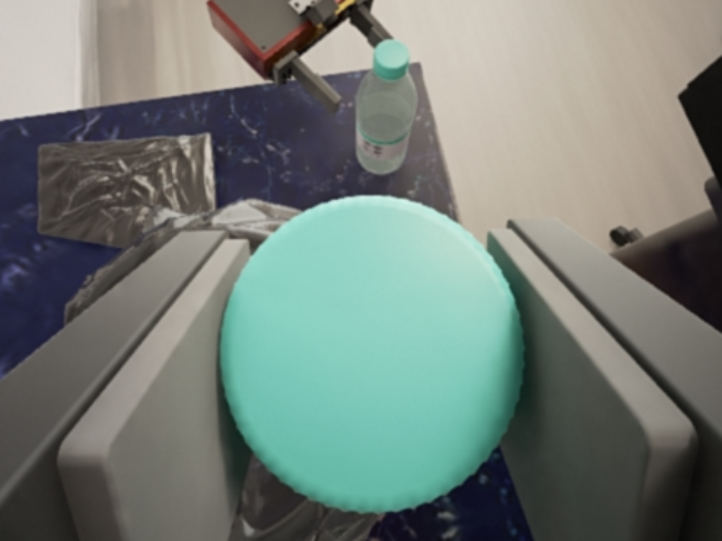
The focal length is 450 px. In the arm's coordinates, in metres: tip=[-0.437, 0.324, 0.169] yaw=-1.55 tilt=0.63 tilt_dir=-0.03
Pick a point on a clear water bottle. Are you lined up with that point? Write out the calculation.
Clear water bottle: at (390, 127)
Where the gripper would land if it went straight down: (360, 352)
Offset right in the image ≈ 0.039 m
Offset up in the image ≈ 0.223 m
Image right, in the arm's axes = (cos(yaw), sin(yaw)) = (cos(-1.55), sin(-1.55)) = (0.021, -1.000)
Image up, in the arm's axes = (-sin(yaw), cos(yaw)) = (1.000, 0.021)
Move = offset right · image right + offset up · image up = 0.039 · (0.021, -1.000) + 0.223 · (1.000, 0.021) = (0.224, -0.034) m
New position = tip + move = (-0.437, 0.324) + (0.224, -0.034) = (-0.213, 0.290) m
Length of the move = √(0.224² + (-0.034)²) = 0.227 m
Lined up (within 0.02 m)? 0.227 ≥ 0.02, so no
